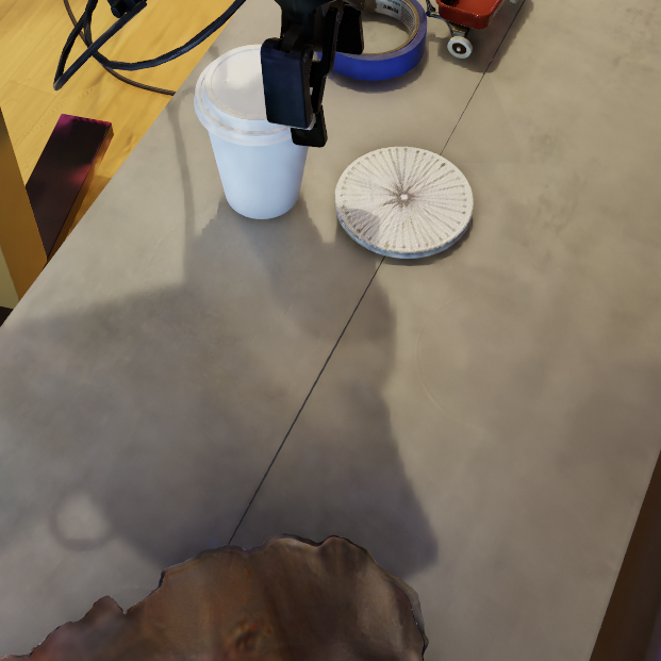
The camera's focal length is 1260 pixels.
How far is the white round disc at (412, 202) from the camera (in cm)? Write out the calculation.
Physical size ≈ 10.4 cm
Edges: (334, 202), (473, 202)
Apparent size = 473 - 334 = 139 px
Depth = focal length · physical size / apparent size = 1260 · 10.4 / 139 = 94.3 cm
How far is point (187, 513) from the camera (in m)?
0.801
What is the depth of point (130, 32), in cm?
219.8
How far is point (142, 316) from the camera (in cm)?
90.1
